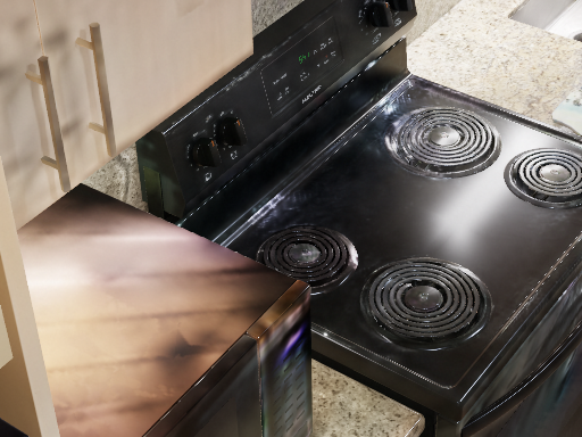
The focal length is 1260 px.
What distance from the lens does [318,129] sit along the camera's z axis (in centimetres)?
249.0

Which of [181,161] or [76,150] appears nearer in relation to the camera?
[76,150]

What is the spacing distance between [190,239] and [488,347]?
54.8 cm

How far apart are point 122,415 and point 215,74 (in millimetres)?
490

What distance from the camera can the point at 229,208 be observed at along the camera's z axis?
2319 mm

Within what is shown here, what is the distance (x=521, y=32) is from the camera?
9.636 feet

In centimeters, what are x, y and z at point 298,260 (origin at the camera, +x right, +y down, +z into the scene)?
(1.3, 7.4, 225.6)

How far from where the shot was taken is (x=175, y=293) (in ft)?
5.91

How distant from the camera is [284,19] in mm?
2366

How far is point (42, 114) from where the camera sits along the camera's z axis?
149.7 cm

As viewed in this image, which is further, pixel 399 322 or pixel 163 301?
pixel 399 322

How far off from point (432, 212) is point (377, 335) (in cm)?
34.1

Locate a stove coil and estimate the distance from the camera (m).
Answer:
[306, 256], 2.262 m

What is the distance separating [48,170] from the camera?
154.4cm

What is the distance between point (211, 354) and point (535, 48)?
1469 millimetres

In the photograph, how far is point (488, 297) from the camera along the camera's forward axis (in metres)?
2.18

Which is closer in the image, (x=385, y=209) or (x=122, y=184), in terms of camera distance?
(x=122, y=184)

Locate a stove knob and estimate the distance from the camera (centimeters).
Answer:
(231, 134), 219.2 centimeters

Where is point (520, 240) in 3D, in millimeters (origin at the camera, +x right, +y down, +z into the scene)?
(418, 40, 2306)
